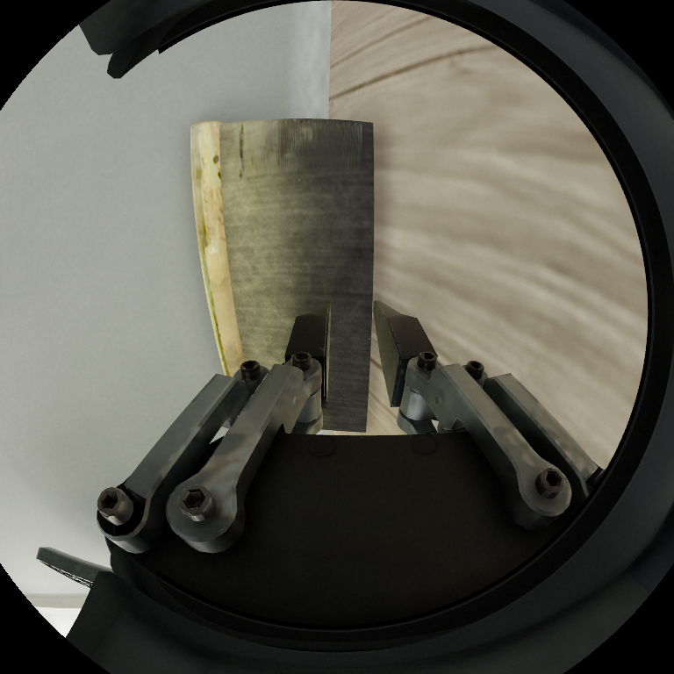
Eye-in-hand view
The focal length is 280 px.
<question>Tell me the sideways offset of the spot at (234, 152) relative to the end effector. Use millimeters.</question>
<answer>57 mm to the left</answer>
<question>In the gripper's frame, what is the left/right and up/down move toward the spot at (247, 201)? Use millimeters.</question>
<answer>51 mm to the left, then 51 mm up</answer>
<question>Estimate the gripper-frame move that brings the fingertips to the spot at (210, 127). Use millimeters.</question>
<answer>68 mm to the left, then 92 mm up, then 8 mm forward</answer>
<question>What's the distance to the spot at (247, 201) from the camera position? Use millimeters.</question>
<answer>120 mm</answer>
